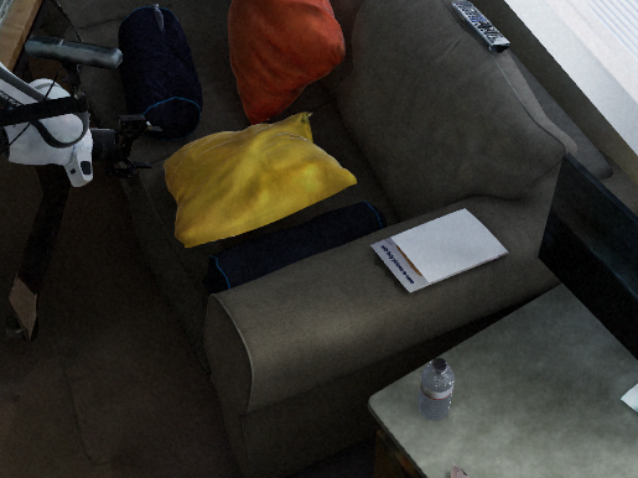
Operator: Does the yellow pillow at (276, 180) stretch wider than 0.8m?
Robot: nope
Operator: Which is nearer in depth, the orange pillow at (291, 19) or the cushion at (472, 118)?
Robot: cushion
Operator: Please report the distance between the lens and the dark blue bolster pillow at (169, 73). Measure in m. A rough figure will do. Number only.
Robot: 2.6
